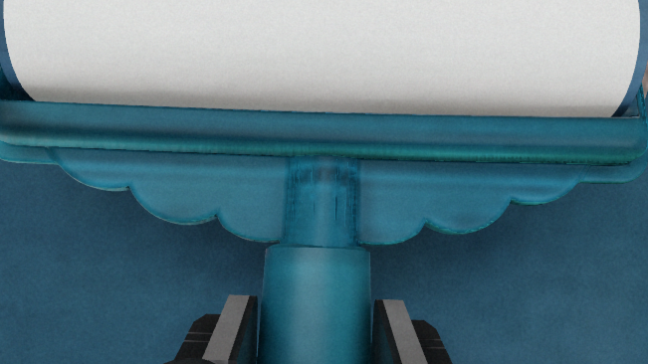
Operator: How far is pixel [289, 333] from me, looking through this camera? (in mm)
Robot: 143
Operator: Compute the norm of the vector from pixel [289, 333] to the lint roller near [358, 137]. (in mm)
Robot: 50
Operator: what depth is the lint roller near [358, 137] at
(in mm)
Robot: 153
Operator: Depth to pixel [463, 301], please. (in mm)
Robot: 243
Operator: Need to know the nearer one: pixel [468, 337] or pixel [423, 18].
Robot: pixel [423, 18]
